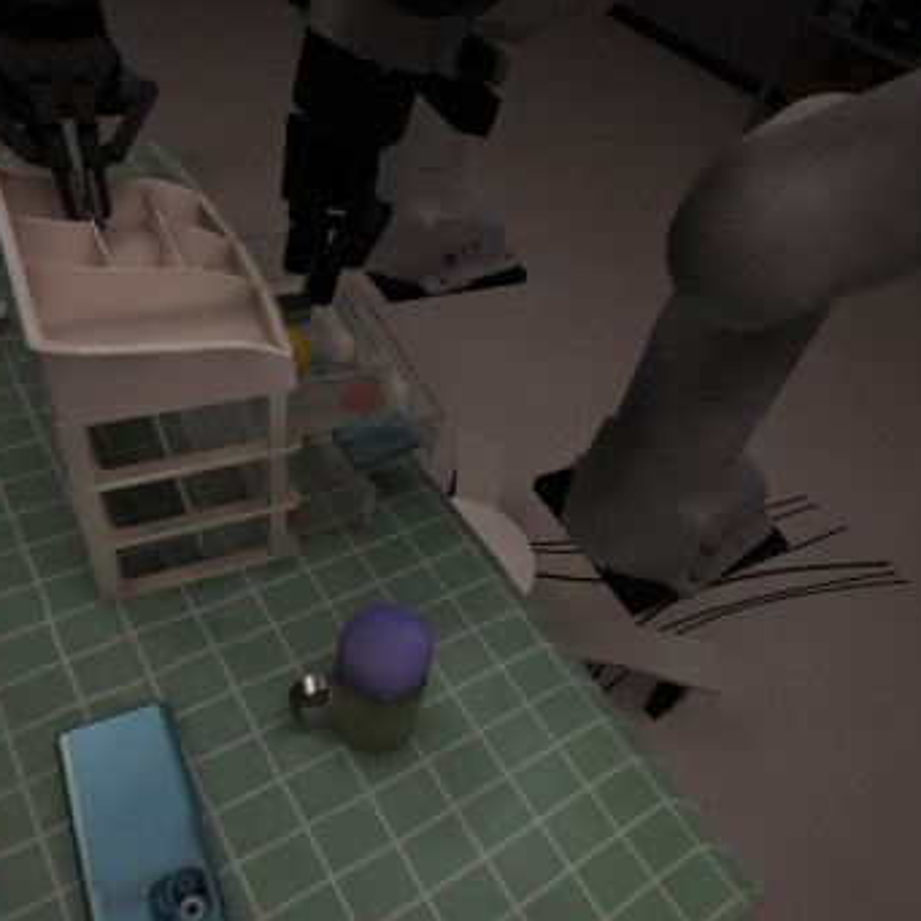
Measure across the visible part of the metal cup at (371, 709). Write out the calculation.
Real size ≈ 9.8 cm
Edge pixels: (286, 694), (421, 719)
Size in the image = √((421 − 286)² + (719 − 694)²) = 137 px
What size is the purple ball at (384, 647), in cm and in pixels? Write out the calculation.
Real size ≈ 6.2 cm
Edge pixels: (384, 602), (384, 699)
Size in the image = 699 − 602 = 97 px
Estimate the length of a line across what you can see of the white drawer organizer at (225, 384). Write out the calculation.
Real size ≈ 30.5 cm
Edge pixels: (181, 186), (286, 556)
Size in the image = √((286 − 181)² + (556 − 186)²) = 385 px
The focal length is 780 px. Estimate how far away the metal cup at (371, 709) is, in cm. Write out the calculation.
Depth = focal length × real size ÷ size in the image = 780 × 9.8 ÷ 137 = 55.8 cm
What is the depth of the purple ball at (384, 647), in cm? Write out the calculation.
Depth = focal length × real size ÷ size in the image = 780 × 6.2 ÷ 97 = 49.9 cm
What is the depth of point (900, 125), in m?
0.417
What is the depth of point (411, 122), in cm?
84.6
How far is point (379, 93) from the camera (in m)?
0.471
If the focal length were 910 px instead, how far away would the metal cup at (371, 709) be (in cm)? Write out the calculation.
Depth = focal length × real size ÷ size in the image = 910 × 9.8 ÷ 137 = 65.1 cm
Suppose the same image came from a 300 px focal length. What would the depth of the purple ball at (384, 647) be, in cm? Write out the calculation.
Depth = focal length × real size ÷ size in the image = 300 × 6.2 ÷ 97 = 19.2 cm
